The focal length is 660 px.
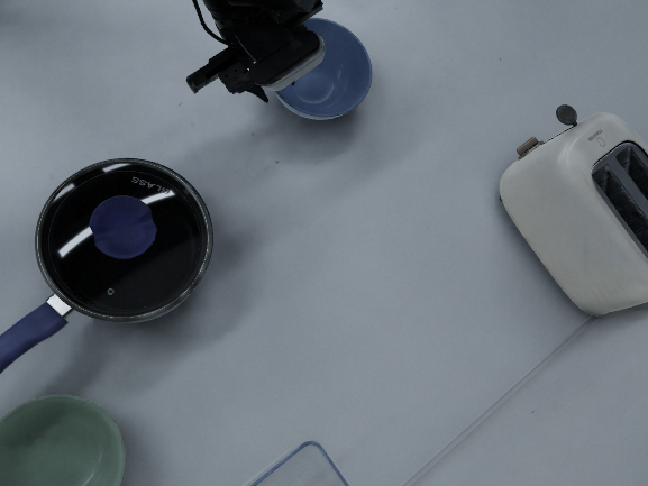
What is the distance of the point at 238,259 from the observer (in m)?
0.793

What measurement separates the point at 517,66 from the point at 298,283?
1.503 feet

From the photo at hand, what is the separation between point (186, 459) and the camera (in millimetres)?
732

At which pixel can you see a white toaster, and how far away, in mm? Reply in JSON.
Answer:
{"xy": [567, 202], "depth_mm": 752}

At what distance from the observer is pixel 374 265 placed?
826 mm

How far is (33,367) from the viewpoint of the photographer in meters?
0.722

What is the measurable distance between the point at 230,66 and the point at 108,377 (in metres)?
0.364

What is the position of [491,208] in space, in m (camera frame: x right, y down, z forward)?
(0.227, -0.047, 0.877)

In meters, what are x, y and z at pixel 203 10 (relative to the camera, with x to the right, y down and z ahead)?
(-0.156, -0.302, 0.857)

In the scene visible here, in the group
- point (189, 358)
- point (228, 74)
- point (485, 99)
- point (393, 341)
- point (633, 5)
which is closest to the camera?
point (228, 74)

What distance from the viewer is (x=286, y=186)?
82.6 cm

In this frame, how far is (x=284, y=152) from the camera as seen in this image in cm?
83.5

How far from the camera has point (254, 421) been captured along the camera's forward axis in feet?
2.476

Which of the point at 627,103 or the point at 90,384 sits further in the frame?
the point at 627,103

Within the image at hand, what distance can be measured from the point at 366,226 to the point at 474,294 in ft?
0.546

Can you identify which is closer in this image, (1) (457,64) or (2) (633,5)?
(1) (457,64)

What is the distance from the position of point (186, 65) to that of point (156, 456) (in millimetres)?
467

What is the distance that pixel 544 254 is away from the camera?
843mm

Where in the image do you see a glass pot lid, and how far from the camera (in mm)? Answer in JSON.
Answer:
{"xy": [122, 250], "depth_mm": 638}
